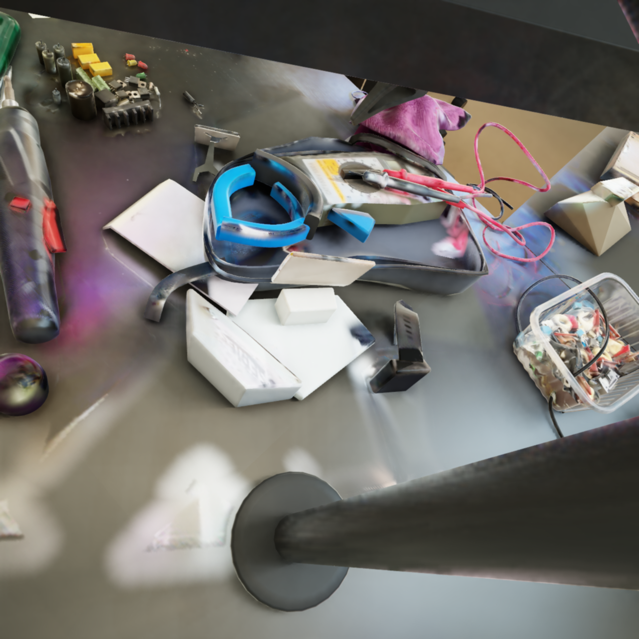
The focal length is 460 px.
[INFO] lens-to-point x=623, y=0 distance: 10.0 cm
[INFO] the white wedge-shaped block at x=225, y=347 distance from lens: 33.0 cm
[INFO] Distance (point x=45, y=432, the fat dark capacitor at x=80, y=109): 29.3 cm
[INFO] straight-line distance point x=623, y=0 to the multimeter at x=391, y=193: 33.4 cm
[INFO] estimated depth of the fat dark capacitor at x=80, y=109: 42.7 cm
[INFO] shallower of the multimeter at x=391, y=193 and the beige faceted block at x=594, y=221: The multimeter
